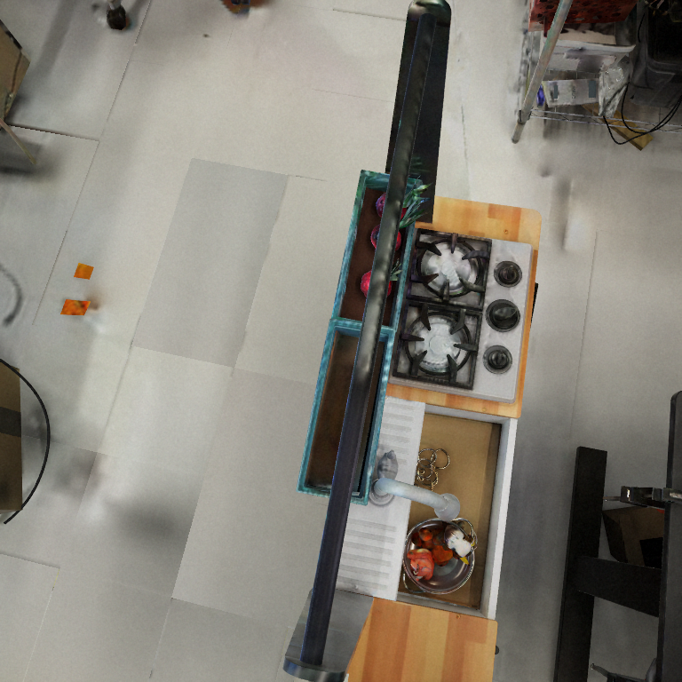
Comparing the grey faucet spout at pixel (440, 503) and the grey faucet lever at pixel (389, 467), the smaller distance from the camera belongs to the grey faucet spout.
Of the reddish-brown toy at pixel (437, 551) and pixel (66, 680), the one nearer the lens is the reddish-brown toy at pixel (437, 551).
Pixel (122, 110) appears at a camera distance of 1.97 m.
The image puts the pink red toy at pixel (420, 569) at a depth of 1.05 m.
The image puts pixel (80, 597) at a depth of 1.59 m.
